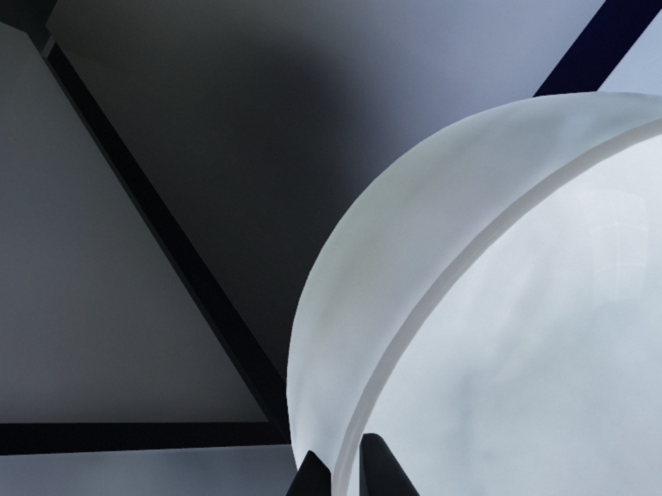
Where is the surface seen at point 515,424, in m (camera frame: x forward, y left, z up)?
(0.180, -0.048, -0.046)

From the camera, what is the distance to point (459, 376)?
17.8 cm

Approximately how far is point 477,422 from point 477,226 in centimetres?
10.2

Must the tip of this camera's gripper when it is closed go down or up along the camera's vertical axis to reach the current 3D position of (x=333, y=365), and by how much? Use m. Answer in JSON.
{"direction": "up", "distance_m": 0.019}

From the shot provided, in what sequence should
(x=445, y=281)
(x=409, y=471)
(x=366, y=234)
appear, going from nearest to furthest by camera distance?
(x=445, y=281)
(x=366, y=234)
(x=409, y=471)

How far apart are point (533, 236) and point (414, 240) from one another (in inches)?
3.18

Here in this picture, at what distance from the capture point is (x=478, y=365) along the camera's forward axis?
17.9cm

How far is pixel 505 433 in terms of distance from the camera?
17.9 centimetres

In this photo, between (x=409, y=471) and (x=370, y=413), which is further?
(x=409, y=471)

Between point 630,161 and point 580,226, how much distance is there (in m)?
0.023

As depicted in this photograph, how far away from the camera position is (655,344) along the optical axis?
171 millimetres

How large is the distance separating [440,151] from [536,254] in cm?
7.1

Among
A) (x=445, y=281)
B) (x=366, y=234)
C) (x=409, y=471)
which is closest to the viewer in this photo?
(x=445, y=281)

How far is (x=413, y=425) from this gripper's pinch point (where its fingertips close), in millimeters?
62

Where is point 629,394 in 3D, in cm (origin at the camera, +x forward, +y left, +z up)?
(17.4, -7.5, -3.7)

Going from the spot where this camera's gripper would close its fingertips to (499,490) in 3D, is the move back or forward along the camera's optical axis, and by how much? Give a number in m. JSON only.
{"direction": "forward", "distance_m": 0.059}

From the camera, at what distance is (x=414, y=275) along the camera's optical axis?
0.094m

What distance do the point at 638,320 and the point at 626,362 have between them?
11 millimetres

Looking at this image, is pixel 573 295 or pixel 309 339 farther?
pixel 573 295

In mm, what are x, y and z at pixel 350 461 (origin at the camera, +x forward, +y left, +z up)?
(96, -3, -30)

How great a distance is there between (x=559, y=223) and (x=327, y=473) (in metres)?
0.097

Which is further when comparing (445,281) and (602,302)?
(602,302)

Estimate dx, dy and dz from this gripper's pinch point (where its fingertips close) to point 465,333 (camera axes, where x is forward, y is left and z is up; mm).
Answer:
(63, -32, 14)

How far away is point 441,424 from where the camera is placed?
6.91 inches

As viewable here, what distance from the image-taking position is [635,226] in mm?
164

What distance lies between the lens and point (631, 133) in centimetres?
9.2

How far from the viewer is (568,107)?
0.107 metres
